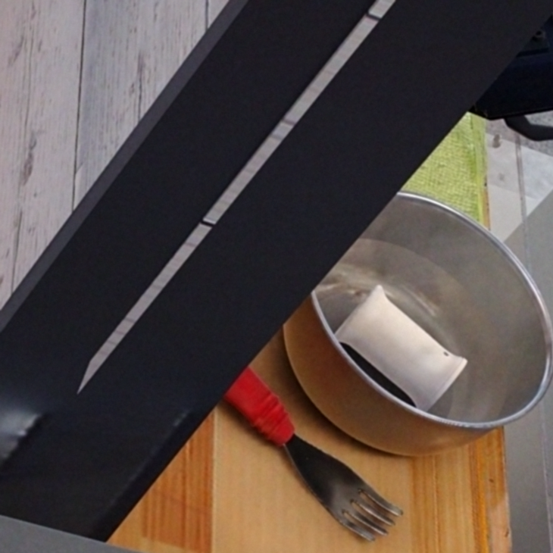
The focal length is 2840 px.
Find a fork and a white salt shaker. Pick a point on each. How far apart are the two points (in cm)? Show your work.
Fork: at (320, 471), depth ≈ 116.6 cm
White salt shaker: at (433, 364), depth ≈ 119.7 cm
Offset in the image plane ≈ 6.4 cm
Depth offset = 119.7 - 116.6 = 3.1 cm
Straight-line distance = √(offset in the image plane² + depth offset²) = √(6.4² + 3.1²) = 7.1 cm
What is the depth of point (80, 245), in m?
0.892
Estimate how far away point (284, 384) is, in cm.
118.5
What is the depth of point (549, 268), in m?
1.667
